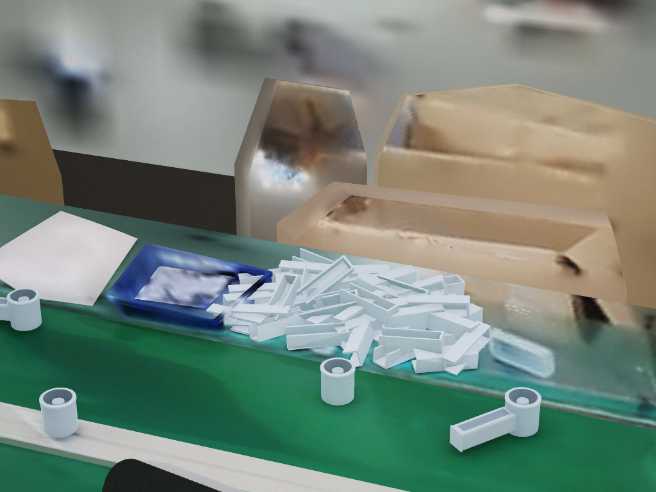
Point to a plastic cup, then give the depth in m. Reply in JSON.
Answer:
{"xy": [54, 400], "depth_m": 2.124}

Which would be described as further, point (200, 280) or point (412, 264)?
point (412, 264)

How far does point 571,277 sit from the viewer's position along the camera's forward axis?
9.141ft

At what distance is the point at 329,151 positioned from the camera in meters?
3.301

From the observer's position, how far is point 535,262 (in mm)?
2796

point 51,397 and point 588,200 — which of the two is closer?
point 51,397

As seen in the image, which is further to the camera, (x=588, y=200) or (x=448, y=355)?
(x=588, y=200)

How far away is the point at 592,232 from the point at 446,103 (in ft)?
2.188

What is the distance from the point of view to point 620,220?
127.34 inches

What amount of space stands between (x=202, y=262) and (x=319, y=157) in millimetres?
813

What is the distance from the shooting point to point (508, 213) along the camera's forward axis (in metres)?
2.781

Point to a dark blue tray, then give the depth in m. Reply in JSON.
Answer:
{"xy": [143, 308], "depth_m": 2.407}

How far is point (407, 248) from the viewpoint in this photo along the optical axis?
2876 millimetres

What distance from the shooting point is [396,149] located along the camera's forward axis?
337.4cm

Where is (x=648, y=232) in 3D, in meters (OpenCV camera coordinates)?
(0.736, -0.030, 3.222)

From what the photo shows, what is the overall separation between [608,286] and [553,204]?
21.33 inches

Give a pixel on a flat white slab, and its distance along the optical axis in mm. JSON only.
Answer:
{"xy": [57, 248], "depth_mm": 2656}

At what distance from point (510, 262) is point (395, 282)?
1.479 ft

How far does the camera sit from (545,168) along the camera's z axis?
10.660ft

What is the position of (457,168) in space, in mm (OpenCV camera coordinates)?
(308, -185, 3334)
